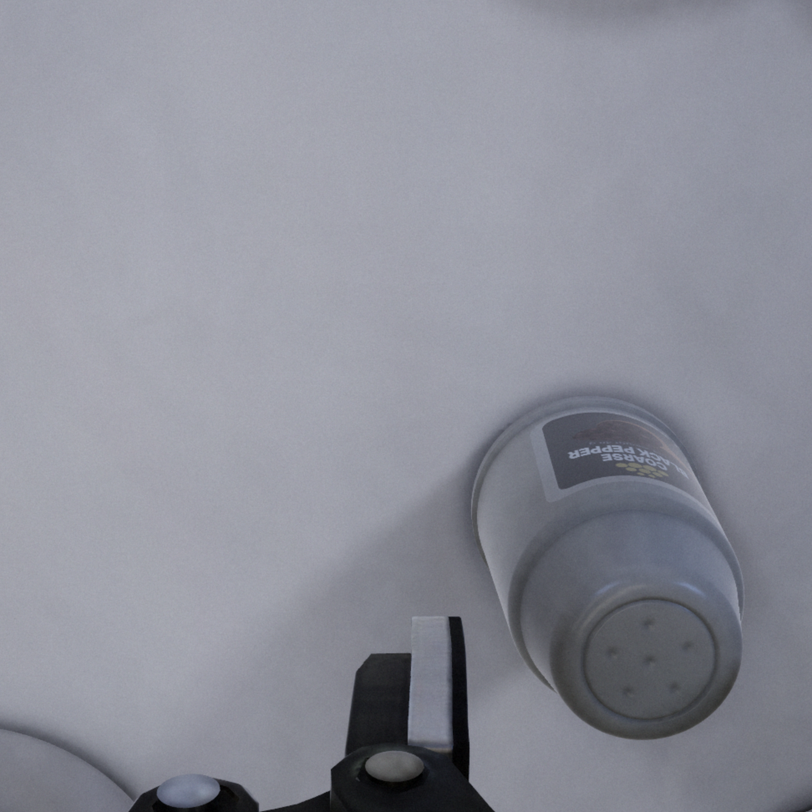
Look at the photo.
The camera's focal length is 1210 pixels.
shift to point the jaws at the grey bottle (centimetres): left by 0.4, then up by 1.2
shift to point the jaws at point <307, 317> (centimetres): left by 5.6, then up by 3.5
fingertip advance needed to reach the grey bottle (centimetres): 1.6
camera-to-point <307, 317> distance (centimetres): 23.2
